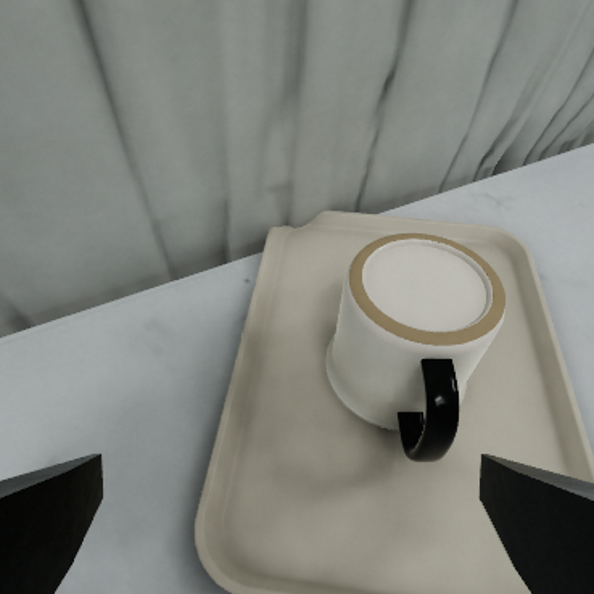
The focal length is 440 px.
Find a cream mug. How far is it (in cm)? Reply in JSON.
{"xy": [420, 298], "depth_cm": 19.5}
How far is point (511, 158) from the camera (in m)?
0.396
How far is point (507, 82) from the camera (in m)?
0.322
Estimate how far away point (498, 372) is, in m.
0.255
